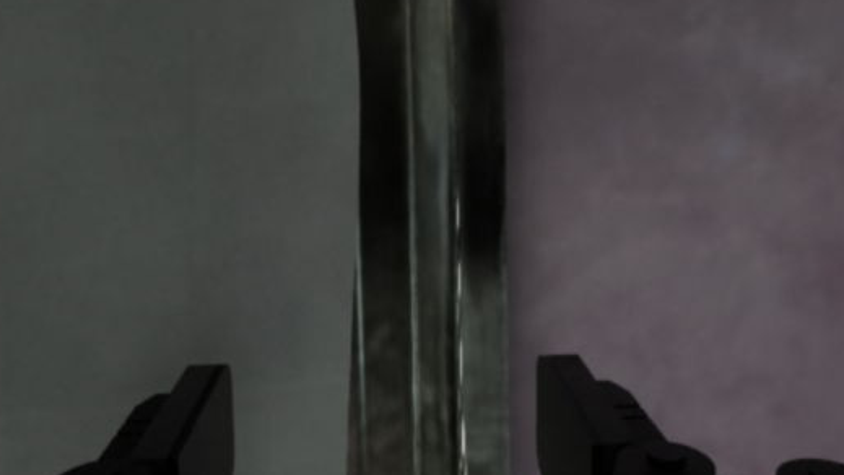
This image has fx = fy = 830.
end effector to pixel <111, 225> axial ... 0.028 meters
fingertip-to-pixel <836, 165> lateral offset ... 0.123 meters right
fingertips to pixel <836, 165> along approach axis ... 0.076 meters
